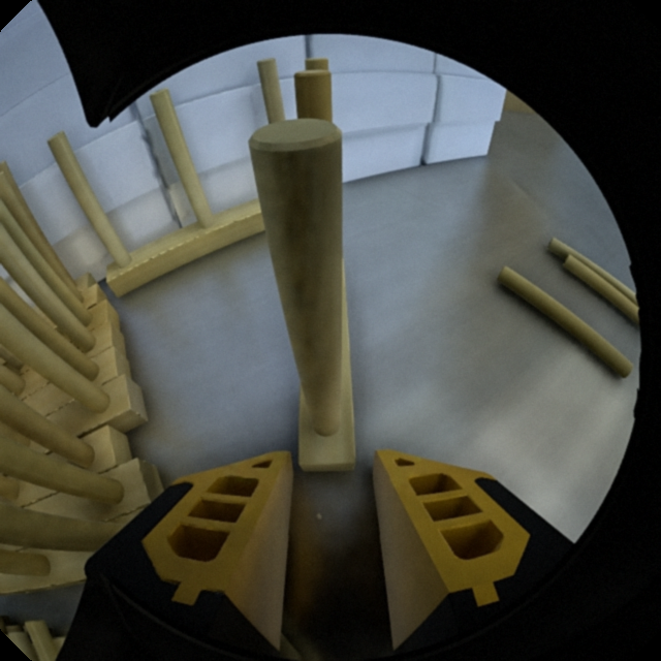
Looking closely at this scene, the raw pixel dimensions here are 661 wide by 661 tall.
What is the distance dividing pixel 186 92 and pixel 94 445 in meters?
0.163

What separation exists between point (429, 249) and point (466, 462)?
113 mm

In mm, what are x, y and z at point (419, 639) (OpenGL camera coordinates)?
(17, -59, -36)

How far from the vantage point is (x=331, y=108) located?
2.49 inches

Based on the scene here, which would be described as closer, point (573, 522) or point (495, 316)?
point (573, 522)

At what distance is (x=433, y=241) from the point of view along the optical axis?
6.51 inches

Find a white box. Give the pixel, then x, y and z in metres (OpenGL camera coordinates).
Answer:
[448,140], at (0.102, 0.163, -0.216)

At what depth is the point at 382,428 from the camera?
0.105m

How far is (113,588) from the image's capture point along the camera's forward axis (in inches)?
0.33

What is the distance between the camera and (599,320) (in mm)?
130

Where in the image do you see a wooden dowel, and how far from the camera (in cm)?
(601, 352), 11.1 cm

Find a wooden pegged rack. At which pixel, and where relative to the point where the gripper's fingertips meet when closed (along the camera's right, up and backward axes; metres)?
(123, 274), offset (-0.113, 0.073, -0.046)

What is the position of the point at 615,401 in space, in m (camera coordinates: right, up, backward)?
(0.139, -0.035, -0.102)

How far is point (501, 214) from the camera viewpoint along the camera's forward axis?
186mm

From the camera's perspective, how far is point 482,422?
10.4 centimetres

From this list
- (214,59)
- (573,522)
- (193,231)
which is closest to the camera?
(573,522)

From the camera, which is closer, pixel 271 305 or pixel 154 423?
pixel 154 423

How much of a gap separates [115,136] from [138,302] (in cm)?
9.0

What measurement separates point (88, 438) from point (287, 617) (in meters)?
0.095

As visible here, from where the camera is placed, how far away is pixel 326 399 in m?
0.065
